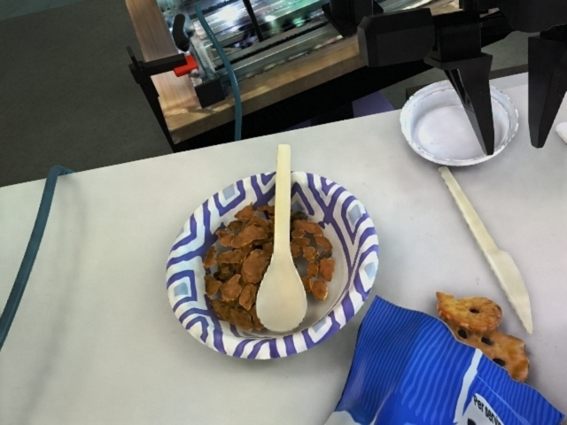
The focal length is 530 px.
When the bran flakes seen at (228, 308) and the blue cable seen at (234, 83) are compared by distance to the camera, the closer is the bran flakes.
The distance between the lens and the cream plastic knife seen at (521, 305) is 34.9cm.
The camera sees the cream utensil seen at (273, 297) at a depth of 37.4cm.
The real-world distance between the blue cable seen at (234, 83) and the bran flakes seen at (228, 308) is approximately 40.4cm.
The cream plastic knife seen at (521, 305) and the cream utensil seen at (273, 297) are 16.7cm apart.
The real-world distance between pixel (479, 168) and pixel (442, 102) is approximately 8.0cm.
